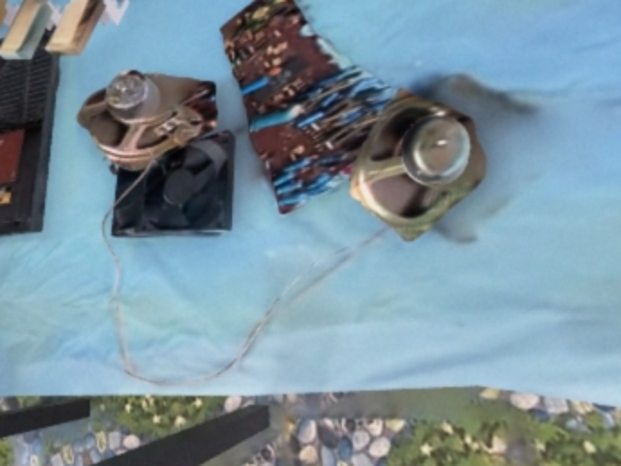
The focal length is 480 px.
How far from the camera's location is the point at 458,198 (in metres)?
0.342

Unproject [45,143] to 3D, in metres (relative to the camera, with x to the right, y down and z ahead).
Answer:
(-0.267, -0.092, 0.450)

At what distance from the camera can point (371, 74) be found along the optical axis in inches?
15.27

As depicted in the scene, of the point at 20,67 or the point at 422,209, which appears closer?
the point at 422,209

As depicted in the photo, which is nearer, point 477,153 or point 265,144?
point 477,153

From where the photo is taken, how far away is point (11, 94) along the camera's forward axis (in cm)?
48.7

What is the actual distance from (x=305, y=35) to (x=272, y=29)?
0.030m

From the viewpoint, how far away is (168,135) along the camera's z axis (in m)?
0.401

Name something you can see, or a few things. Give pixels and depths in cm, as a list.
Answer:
- metallic speaker (173,99): 40.7 cm

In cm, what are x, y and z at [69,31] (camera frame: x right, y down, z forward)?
(-18.6, -15.6, 34.4)

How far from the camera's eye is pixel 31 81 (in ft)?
1.583

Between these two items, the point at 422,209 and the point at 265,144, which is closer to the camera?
the point at 422,209

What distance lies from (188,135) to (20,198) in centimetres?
19.2

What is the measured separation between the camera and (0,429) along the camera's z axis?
865mm

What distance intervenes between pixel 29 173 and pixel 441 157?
1.274 ft

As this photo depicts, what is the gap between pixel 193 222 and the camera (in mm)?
387

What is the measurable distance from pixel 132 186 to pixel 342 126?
0.182 meters

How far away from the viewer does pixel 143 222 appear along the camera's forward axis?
1.310 feet
